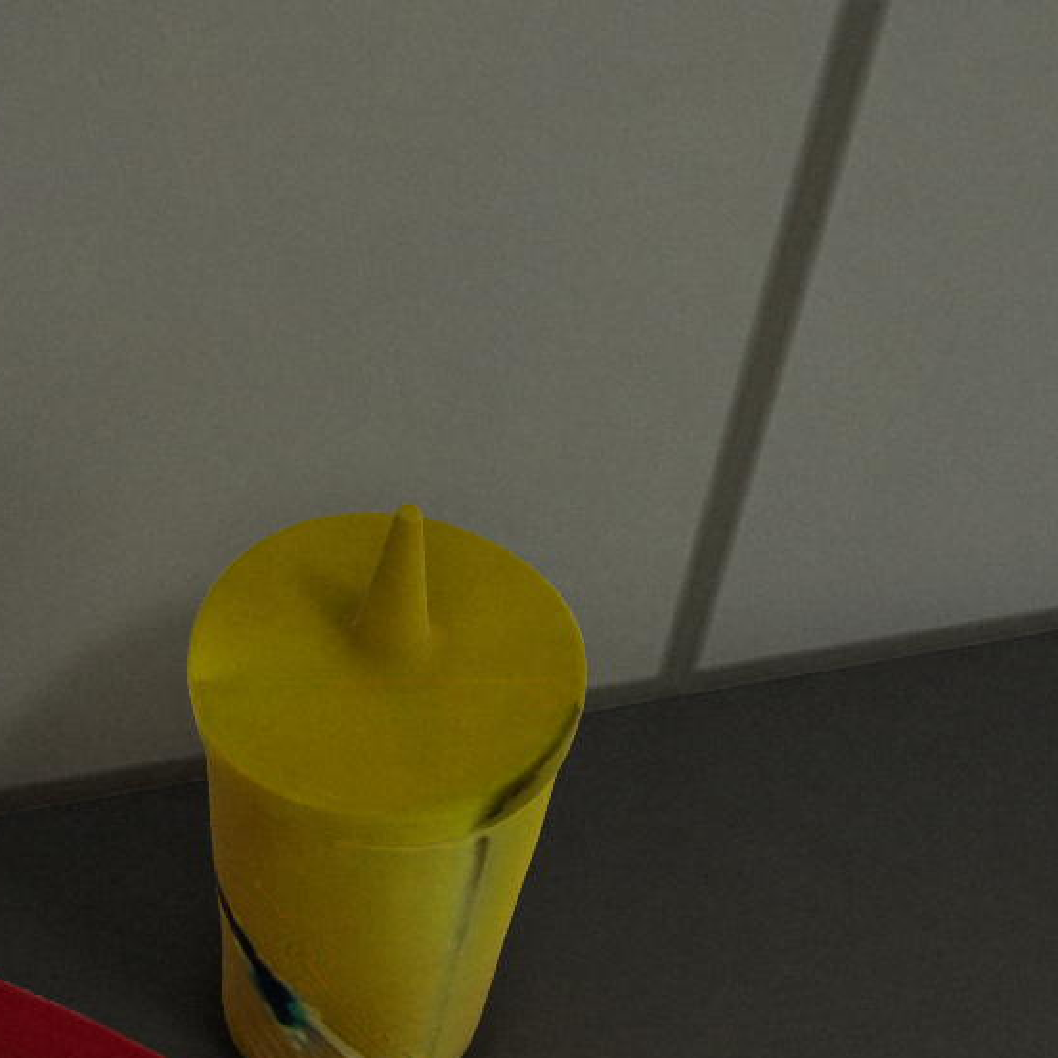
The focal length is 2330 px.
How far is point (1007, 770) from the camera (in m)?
0.618
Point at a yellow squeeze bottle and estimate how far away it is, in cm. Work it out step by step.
Location: (408, 942)
Edge pixels: (222, 925), (503, 944)
Size in pixels = sqrt((503 - 222)^2 + (944 - 925)^2) = 282 px
Physical size: about 6.0 cm
Depth = focal length * physical size / size in pixels = 2330 * 6.0 / 282 = 49.6 cm
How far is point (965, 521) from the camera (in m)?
0.610
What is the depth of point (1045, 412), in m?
0.587
